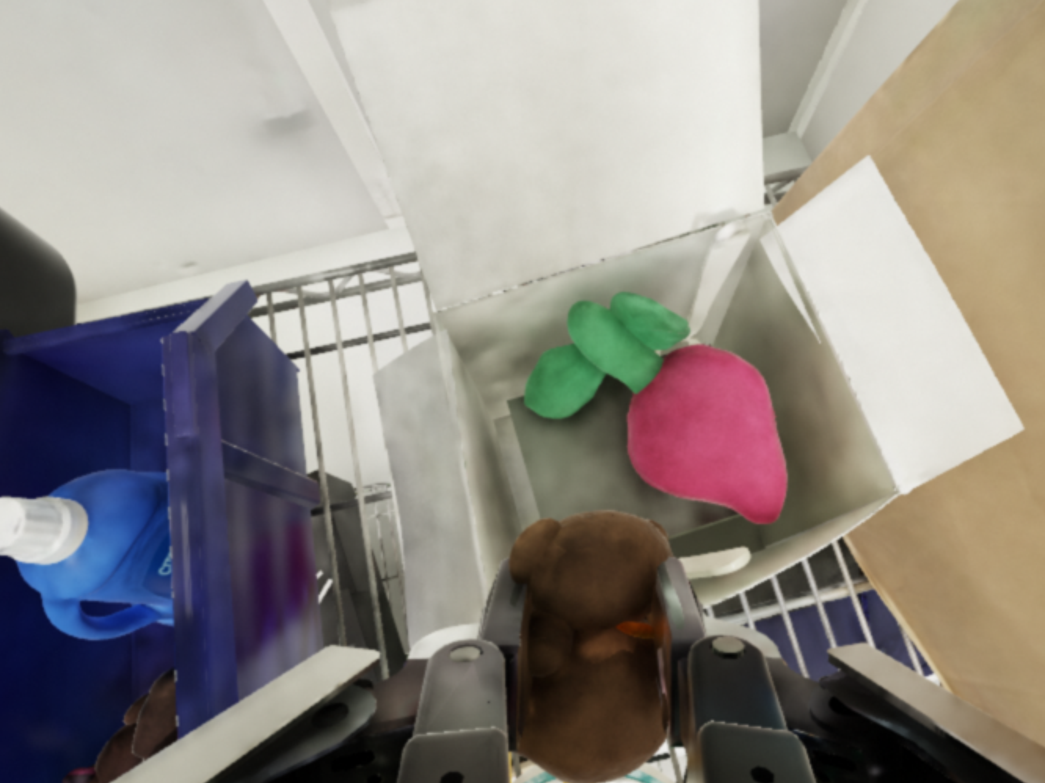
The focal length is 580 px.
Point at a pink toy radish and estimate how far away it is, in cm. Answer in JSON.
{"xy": [719, 422], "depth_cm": 21.5}
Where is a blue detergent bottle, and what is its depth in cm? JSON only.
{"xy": [65, 538], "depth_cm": 21.1}
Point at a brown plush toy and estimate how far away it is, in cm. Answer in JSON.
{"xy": [601, 578], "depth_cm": 11.9}
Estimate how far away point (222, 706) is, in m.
0.187
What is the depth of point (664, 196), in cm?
22.3
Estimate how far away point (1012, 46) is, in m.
0.205
